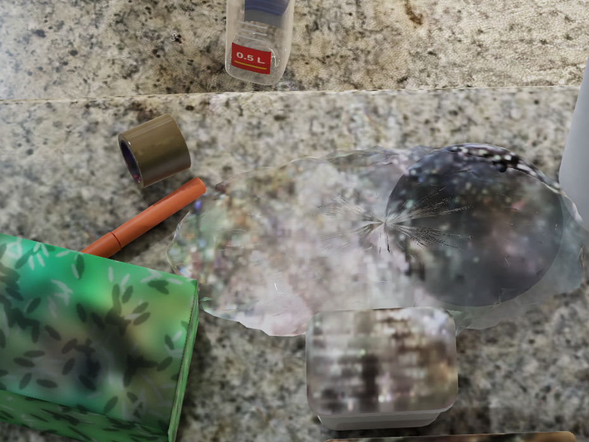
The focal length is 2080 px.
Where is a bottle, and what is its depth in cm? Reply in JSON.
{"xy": [246, 48], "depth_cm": 203.0}
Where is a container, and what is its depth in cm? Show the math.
Position in the image: (344, 351)
Edges: (306, 371), (457, 365)
Apparent size = √((457 − 306)² + (371 − 365)²) = 151 px
Real size ≈ 12.8 cm
Depth = focal length × real size ÷ apparent size = 2080 × 12.8 ÷ 151 = 176.3 cm
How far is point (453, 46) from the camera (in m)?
2.107
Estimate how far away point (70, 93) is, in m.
2.086
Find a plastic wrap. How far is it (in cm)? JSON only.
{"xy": [426, 243], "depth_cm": 182.7}
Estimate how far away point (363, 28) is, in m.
2.118
